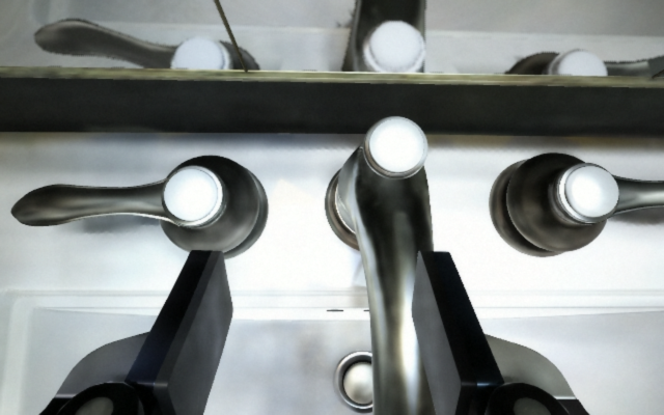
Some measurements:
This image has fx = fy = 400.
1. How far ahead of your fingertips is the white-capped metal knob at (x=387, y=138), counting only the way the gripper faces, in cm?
7.3
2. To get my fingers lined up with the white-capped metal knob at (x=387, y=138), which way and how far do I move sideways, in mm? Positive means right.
25
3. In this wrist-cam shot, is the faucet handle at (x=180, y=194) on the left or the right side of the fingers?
left
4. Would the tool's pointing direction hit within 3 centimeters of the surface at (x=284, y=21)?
no
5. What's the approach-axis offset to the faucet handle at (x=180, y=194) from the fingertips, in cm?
9.4
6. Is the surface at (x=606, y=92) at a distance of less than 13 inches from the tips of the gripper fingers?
yes
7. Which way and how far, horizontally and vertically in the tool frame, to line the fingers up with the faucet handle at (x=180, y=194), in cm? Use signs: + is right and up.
-7.3, -2.8
